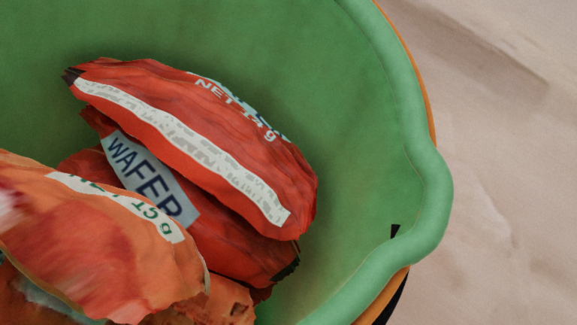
Edge to edge, how wide is the red candy at (x=158, y=113) in centimeters?
Answer: about 3.1 centimeters
Could you tell me how long the red candy at (x=158, y=113) is in the real world in centimeters?
Answer: about 8.8 centimeters
How much distance separates the camera from the red candy at (x=158, y=113) in centimeters?
Answer: about 35.2 centimeters
How far is the orange candy at (x=54, y=230) from me, looking through this camera in centimeters?
Answer: about 30.7 centimeters
